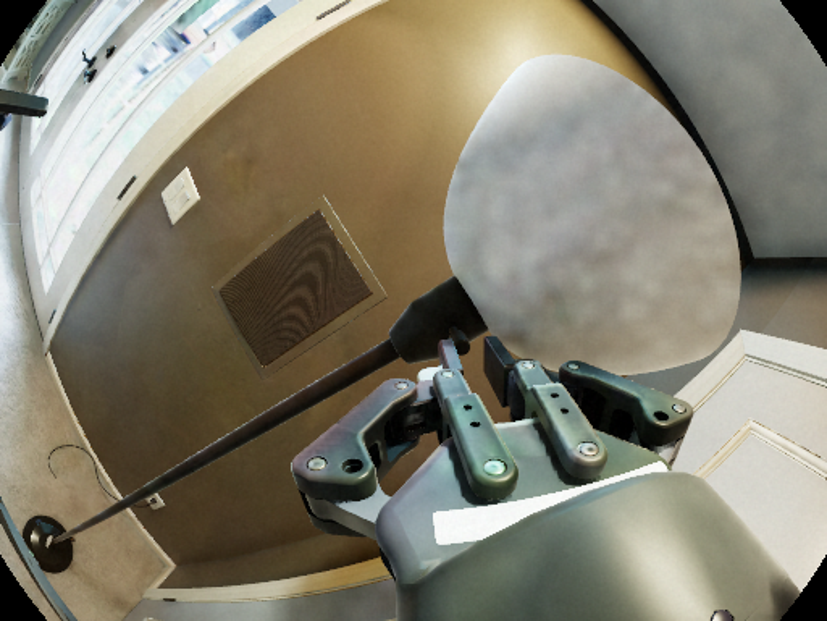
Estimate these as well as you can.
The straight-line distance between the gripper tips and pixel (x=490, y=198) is 8 centimetres.
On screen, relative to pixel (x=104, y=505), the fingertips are higher.
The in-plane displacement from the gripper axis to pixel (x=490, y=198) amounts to 1 centimetre right and 8 centimetres up.
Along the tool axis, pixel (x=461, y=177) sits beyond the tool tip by 4 centimetres.
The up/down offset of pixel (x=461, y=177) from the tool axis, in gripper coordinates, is 10 centimetres up.
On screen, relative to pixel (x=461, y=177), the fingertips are lower.
